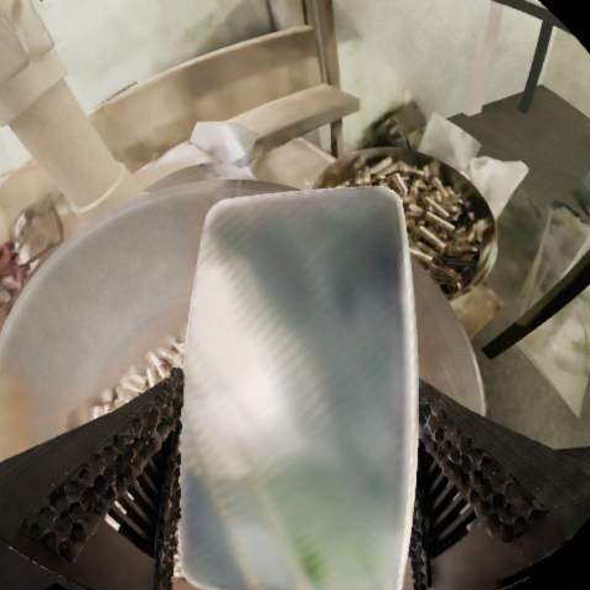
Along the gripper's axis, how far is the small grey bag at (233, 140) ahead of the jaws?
33.9cm
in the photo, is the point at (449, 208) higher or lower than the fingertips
higher
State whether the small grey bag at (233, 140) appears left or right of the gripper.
left
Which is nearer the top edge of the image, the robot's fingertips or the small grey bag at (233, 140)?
the small grey bag at (233, 140)
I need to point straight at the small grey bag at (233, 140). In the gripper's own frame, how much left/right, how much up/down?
8.1cm left, 8.8cm up
